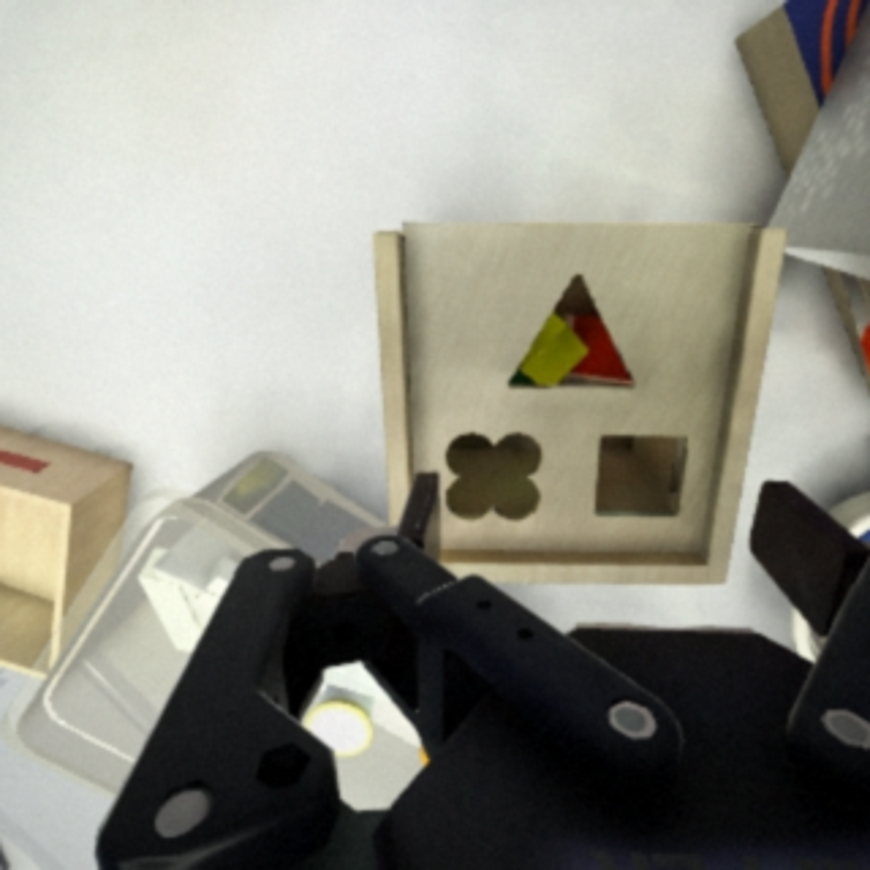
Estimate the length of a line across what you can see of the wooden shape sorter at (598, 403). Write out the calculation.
True size ≈ 13.8 cm
Edge pixels: (383, 403), (757, 403)
Size in the image = 757 - 383 = 374 px
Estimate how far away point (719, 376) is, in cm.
21.8
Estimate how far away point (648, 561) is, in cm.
23.7
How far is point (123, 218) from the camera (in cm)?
33.1
